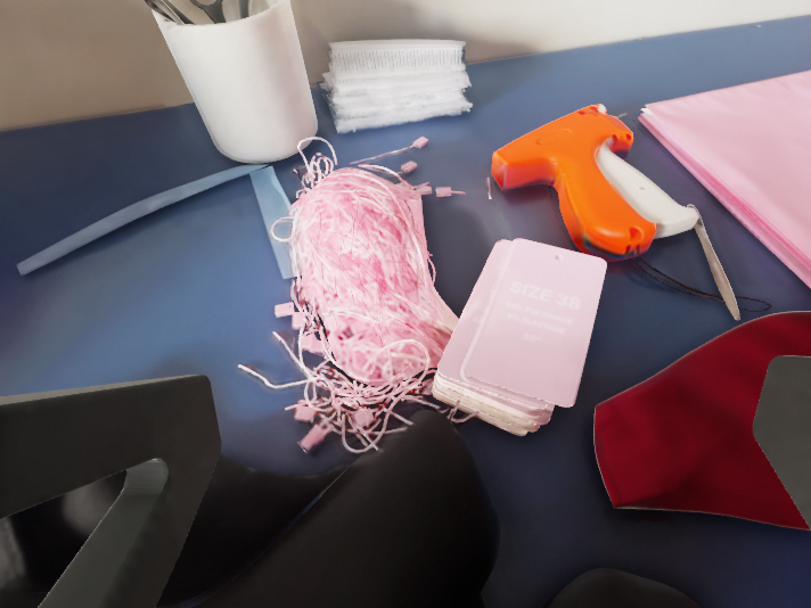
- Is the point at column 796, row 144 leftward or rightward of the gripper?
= right
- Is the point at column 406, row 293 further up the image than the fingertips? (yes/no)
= yes
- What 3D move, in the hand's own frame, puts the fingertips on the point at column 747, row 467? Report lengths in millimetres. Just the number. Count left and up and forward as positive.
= (-119, -81, 92)
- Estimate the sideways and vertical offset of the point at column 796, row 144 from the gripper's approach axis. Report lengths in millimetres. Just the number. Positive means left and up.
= (-233, 46)
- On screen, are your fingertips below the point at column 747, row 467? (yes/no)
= no
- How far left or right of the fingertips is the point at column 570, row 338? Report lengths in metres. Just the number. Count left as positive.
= -0.050
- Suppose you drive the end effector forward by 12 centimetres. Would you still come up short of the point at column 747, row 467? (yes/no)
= no
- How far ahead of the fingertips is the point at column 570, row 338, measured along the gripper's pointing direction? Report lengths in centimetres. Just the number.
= 12.2
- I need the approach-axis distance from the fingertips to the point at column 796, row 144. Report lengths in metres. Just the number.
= 0.269
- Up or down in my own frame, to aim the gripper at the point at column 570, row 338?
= down
